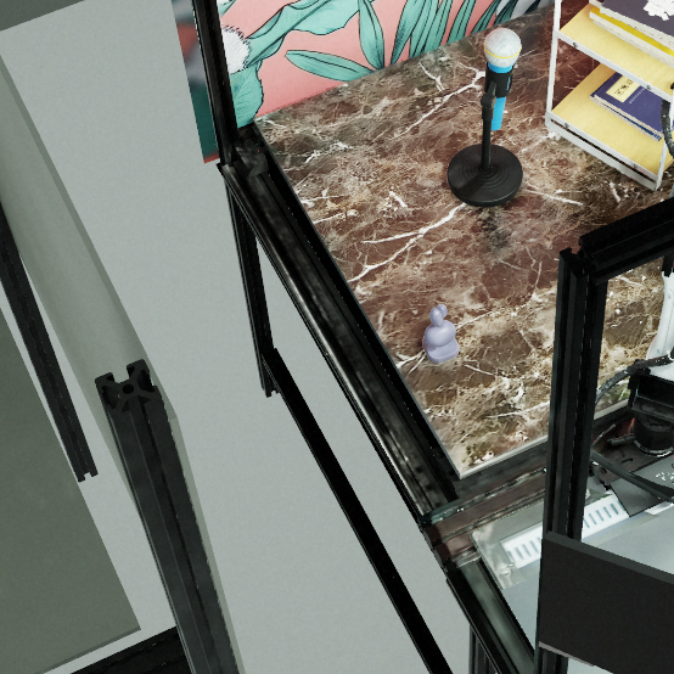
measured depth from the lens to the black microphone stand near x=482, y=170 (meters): 2.54
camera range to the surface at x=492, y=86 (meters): 2.42
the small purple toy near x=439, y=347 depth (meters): 2.39
